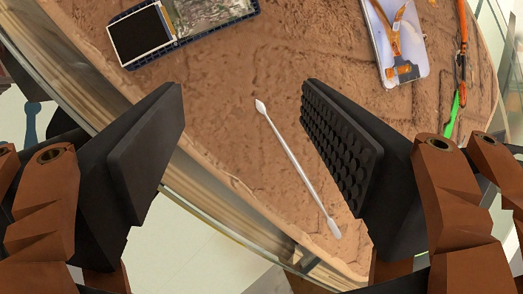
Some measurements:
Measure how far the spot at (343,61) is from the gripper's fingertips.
131 mm, roughly.
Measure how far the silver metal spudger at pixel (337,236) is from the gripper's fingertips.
196 mm, roughly.
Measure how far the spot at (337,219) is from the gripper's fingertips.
180 mm, roughly.
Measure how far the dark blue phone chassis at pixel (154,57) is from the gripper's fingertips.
97 mm, roughly.
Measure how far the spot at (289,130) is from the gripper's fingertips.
97 mm, roughly.
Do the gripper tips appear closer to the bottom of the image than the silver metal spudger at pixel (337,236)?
No.
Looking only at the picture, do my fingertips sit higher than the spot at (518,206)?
Yes.
